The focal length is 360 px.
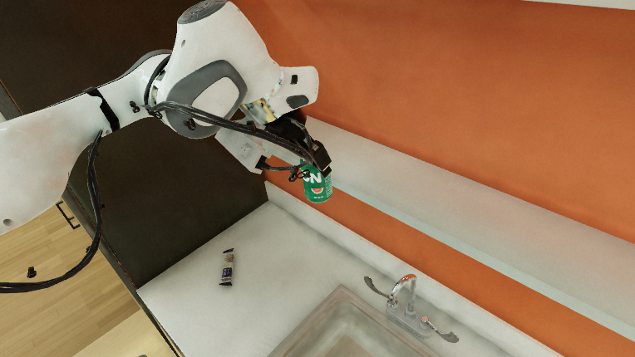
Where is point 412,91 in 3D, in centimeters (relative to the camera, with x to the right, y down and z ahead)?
(20.8, -19.0, 78.7)

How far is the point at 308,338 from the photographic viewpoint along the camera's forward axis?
1.094m

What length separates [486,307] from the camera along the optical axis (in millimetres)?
963

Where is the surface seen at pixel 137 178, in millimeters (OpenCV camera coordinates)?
(-547, -1, 1092)

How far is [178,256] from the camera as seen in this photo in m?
1.324

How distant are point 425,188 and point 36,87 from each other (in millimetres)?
914

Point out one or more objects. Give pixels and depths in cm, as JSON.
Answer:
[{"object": "faucet spout", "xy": [393, 291], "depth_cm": 90.5}, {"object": "wrapped snack", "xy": [225, 279], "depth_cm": 122.9}, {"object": "faucet handle", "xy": [448, 337], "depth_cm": 94.7}]

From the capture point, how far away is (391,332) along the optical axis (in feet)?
3.456

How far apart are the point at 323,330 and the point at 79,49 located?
1034mm

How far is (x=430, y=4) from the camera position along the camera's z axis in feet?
2.183

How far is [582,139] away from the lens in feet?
1.970

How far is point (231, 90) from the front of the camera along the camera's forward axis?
1.534 feet

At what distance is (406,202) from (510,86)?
28.4cm

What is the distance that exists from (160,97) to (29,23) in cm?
58.7

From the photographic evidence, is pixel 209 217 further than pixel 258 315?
Yes

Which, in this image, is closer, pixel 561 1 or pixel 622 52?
pixel 561 1

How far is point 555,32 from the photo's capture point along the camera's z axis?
553 millimetres

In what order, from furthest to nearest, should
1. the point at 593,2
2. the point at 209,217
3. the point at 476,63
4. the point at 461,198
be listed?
1. the point at 209,217
2. the point at 461,198
3. the point at 476,63
4. the point at 593,2
